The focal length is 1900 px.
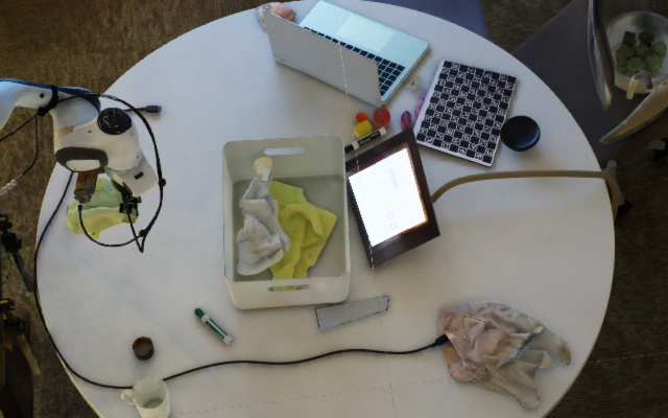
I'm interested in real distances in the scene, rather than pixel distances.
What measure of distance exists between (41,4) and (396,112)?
157.2 centimetres

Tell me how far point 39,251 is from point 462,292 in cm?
101.7

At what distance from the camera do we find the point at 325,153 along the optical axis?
456.3cm

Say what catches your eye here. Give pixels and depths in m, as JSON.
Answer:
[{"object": "calibration board", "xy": [470, 119], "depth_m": 4.694}, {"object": "crumpled cloth", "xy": [461, 350], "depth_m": 4.335}, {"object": "silver laptop", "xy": [384, 62], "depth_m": 4.785}, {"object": "grey cloth", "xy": [256, 249], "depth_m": 4.441}, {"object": "black tablet", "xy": [395, 182], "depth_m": 4.534}]

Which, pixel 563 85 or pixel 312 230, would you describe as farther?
pixel 563 85

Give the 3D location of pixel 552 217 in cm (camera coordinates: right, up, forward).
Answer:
(52.3, -2.1, 455.8)

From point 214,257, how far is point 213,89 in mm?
482

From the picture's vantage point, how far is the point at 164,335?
14.550 ft

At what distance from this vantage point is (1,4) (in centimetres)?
583.5

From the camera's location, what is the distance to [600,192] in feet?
15.054

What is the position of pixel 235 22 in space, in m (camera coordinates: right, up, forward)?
(-0.253, 0.478, 4.881)

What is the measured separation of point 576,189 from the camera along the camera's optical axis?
459.5 cm

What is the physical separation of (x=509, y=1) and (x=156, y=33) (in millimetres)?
1076

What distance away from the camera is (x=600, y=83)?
191.49 inches

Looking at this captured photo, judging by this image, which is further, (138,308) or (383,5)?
(383,5)

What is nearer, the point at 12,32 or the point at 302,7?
the point at 302,7

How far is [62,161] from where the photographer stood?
3.965 m

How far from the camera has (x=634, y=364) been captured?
515.0 centimetres
